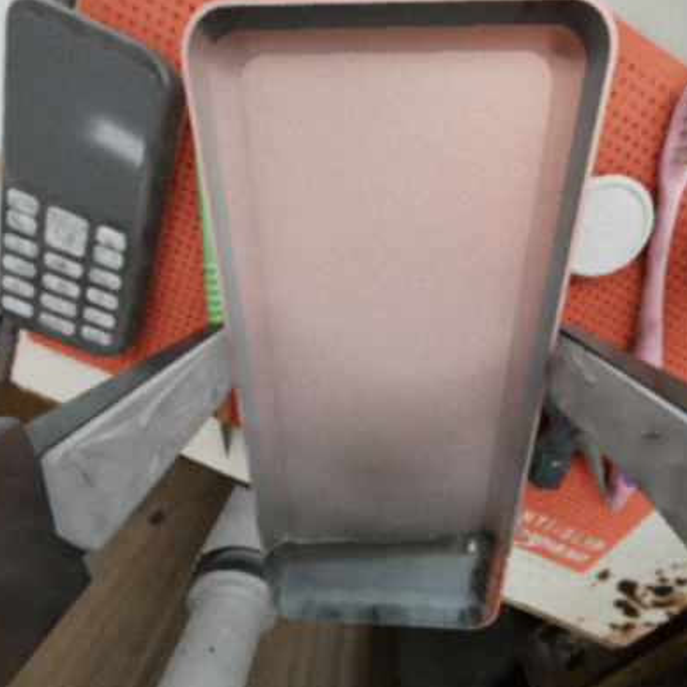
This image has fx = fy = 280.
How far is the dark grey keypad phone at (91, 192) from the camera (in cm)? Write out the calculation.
Actual size ≈ 10.8 cm
Opposite edges: (87, 353), (97, 21)
Size in the image = √((97 − 87)² + (353 − 21)²) = 332 px
Distance from the camera = focal length × actual size ÷ size in the image = 280 × 10.8 ÷ 332 = 9.1 cm
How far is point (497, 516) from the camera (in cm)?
8.3
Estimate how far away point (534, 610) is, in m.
0.171
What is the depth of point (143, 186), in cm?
9.2
